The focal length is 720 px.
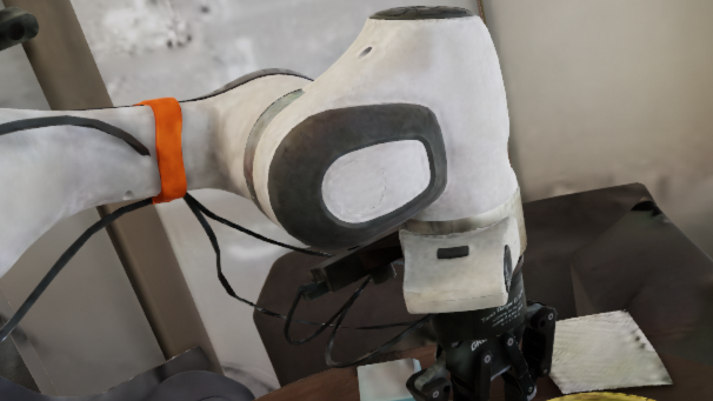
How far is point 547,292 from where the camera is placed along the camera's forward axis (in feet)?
5.099

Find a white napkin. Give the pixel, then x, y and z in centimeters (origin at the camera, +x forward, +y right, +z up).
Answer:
[606, 356], at (66.5, 23.6, -14.8)

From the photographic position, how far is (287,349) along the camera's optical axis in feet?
5.483

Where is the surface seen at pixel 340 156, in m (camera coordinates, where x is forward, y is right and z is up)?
(0.398, -0.009, 0.024)

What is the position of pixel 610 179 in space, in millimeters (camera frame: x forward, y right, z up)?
(1835, 659, 55)

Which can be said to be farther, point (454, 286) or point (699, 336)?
point (699, 336)

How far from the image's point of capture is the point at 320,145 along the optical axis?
39.7 cm

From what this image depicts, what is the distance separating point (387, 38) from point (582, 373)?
391 millimetres

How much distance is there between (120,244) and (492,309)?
5.622ft

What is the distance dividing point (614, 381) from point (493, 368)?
0.510 feet

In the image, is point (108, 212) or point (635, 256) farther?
point (108, 212)

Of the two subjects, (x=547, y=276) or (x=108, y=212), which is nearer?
(x=547, y=276)

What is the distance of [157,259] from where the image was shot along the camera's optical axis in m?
2.044

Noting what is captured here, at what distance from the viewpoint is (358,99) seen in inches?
16.36

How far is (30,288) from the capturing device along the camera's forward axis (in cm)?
222.8

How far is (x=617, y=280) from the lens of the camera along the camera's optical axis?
1345 millimetres

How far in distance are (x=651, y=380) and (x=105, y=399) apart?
1497mm

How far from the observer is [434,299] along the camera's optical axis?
0.437m
